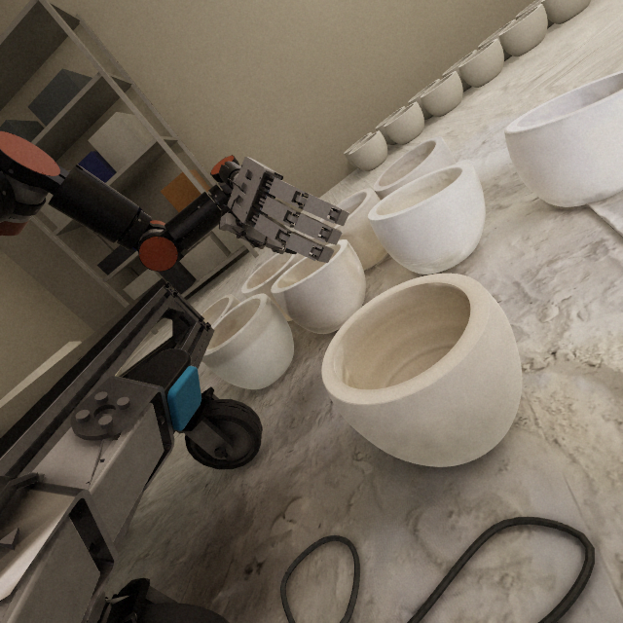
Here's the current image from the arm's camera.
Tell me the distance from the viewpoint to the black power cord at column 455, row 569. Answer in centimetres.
34.9 cm.
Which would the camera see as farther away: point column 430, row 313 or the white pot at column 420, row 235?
The white pot at column 420, row 235.
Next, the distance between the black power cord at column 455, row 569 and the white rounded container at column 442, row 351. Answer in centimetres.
26.5 cm.
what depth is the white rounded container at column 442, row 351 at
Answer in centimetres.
52.4 cm.
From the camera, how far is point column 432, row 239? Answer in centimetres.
68.9 cm.
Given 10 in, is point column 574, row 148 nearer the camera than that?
No.
